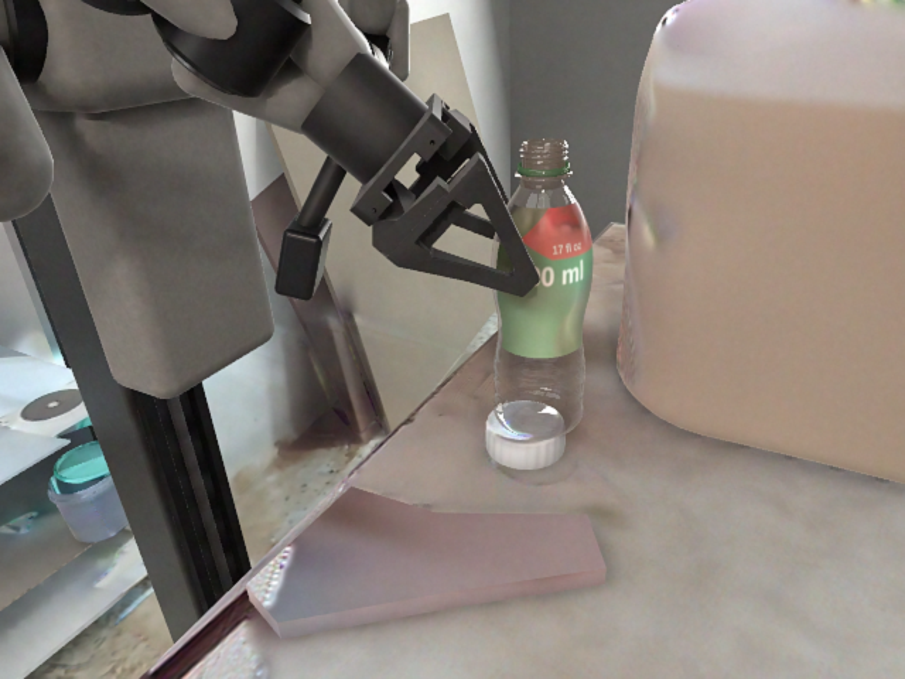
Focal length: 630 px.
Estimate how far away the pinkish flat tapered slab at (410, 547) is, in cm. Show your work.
Actual size ≈ 18.9 cm
Edge pixels: (257, 573), (588, 517)
Size in pixels = sqrt((588 - 257)^2 + (573 - 517)^2) = 336 px
Distance from the camera = focal length * actual size / size in pixels = 630 * 18.9 / 336 = 35.4 cm
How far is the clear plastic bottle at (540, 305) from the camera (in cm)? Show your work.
Actual size ≈ 18.7 cm
Edge pixels: (531, 438), (553, 138)
Size in pixels = sqrt((553 - 531)^2 + (438 - 138)^2) = 301 px
Distance from the camera = focal length * actual size / size in pixels = 630 * 18.7 / 301 = 39.1 cm
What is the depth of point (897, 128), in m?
0.319
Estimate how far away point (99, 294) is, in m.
0.599
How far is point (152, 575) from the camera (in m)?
0.918
